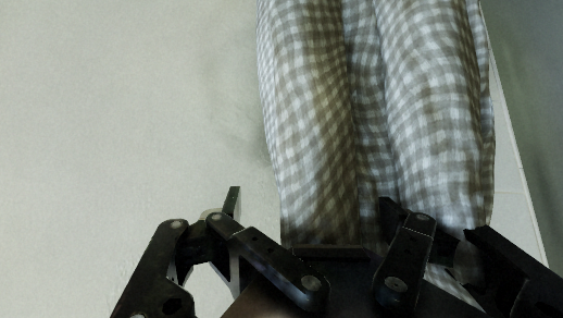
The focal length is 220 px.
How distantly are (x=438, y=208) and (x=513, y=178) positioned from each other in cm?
23.1

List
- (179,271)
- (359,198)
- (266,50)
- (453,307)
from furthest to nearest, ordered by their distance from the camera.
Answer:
(266,50) > (359,198) > (179,271) > (453,307)

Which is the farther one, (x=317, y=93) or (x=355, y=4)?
(x=355, y=4)

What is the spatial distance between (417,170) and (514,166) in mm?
235

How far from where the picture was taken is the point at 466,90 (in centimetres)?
12.9

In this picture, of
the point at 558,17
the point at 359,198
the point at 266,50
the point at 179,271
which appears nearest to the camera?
the point at 179,271

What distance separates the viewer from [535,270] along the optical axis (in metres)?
0.087

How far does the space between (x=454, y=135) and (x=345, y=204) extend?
0.208ft

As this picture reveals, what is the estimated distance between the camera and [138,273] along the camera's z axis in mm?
72

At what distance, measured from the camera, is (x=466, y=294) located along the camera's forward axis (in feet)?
0.368

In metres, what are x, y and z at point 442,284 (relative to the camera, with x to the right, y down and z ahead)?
(0.083, 0.065, 0.127)

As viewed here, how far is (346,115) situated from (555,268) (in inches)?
20.10

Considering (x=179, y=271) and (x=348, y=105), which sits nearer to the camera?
(x=179, y=271)

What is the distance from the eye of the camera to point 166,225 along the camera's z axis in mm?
99

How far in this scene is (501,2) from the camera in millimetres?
524

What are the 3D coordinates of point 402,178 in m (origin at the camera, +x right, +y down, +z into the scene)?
(0.069, 0.011, 0.139)

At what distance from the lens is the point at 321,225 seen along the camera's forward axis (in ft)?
0.373

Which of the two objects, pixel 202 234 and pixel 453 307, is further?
pixel 202 234

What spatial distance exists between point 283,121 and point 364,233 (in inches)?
3.07

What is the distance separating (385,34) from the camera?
0.480 feet

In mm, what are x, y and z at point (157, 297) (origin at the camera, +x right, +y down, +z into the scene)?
(-38, 42, 64)

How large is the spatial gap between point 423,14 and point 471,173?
93 millimetres

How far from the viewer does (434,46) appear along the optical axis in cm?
13.3
